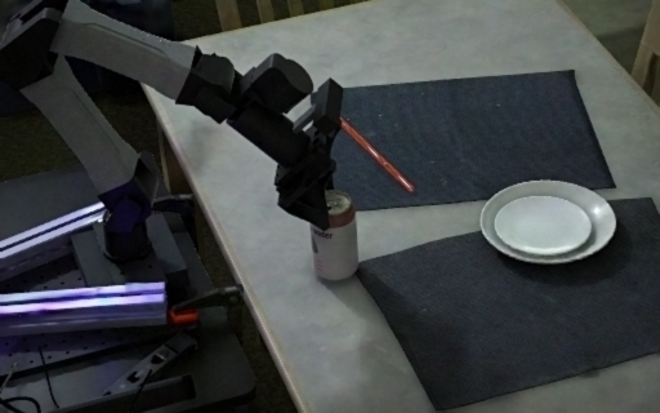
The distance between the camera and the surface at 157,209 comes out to 2.6 m.
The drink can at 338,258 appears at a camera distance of 2.4 m.
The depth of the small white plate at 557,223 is 2.5 m.
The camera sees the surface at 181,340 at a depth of 2.4 m.
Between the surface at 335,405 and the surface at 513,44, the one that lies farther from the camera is the surface at 513,44.
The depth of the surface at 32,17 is 2.3 m.
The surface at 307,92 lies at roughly 2.3 m from the camera.
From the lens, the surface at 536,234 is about 2.5 m away.
